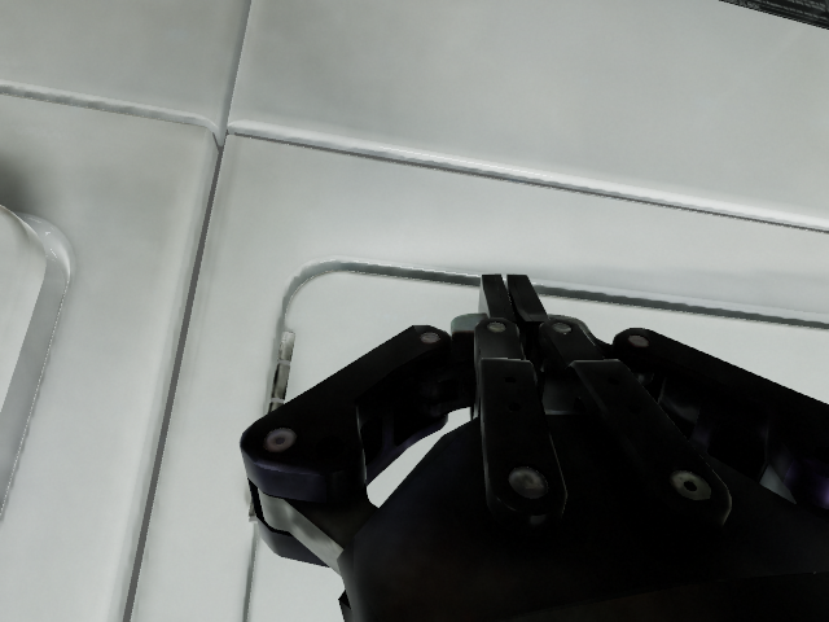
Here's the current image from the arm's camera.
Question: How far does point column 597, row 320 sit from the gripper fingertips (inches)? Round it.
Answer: 4 in

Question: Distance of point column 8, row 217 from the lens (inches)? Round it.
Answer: 7 in

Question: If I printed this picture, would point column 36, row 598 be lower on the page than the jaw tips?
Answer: yes

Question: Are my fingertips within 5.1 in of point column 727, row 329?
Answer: no

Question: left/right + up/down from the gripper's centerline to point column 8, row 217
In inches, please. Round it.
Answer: left: 7 in, up: 1 in

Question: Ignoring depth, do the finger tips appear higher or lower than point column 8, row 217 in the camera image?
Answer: lower

